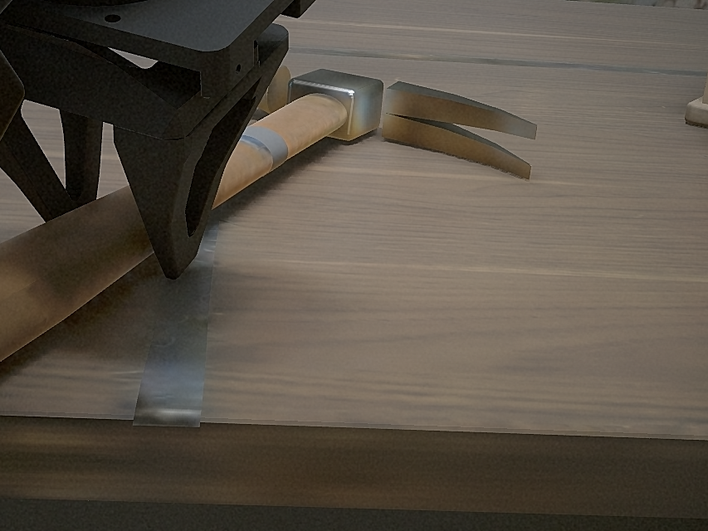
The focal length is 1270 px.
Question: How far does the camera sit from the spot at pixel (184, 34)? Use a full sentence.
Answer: The spot at pixel (184, 34) appears at a camera distance of 30.3 cm.

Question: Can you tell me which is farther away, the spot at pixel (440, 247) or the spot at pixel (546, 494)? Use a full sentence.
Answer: Of the spot at pixel (440, 247) and the spot at pixel (546, 494), the one with the larger depth is the spot at pixel (440, 247).

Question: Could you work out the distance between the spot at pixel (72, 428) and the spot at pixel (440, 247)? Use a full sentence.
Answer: Measured in 3D, the distance from the spot at pixel (72, 428) to the spot at pixel (440, 247) is 17.1 cm.

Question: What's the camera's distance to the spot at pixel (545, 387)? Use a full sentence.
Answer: The image puts the spot at pixel (545, 387) at a depth of 34.1 cm.

